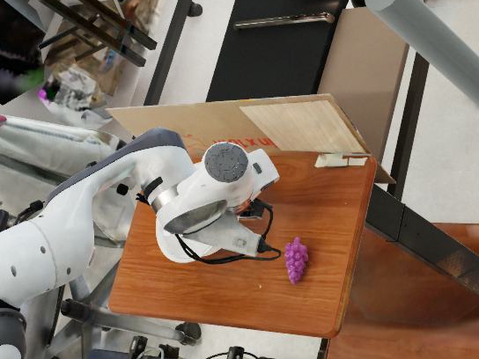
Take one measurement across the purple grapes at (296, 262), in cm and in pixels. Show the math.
Actual size ≈ 7.2 cm
Endpoints: (294, 240), (299, 279)
Size in pixels = sqrt((299 - 294)^2 + (279 - 240)^2) = 39 px
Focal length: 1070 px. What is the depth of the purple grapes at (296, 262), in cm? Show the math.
Distance = focal length * actual size / size in pixels = 1070 * 7.2 / 39 = 197.5 cm
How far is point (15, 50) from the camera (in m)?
3.79
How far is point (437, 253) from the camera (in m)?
2.21
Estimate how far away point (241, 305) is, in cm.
202.2
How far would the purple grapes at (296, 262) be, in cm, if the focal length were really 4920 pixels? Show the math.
Distance = focal length * actual size / size in pixels = 4920 * 7.2 / 39 = 908.3 cm
